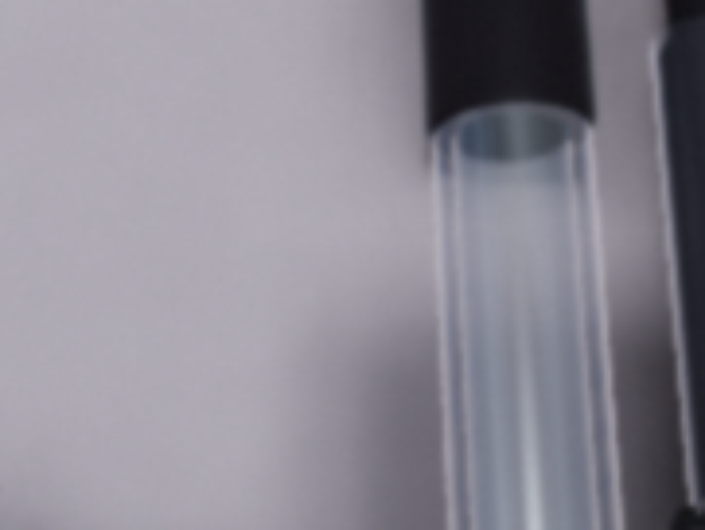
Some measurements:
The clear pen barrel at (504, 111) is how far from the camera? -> 0.095 m
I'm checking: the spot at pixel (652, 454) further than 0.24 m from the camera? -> nope
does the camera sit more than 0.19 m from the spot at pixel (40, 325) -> nope
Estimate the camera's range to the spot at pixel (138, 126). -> 0.101 m
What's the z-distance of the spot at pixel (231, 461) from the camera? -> 0.095 m
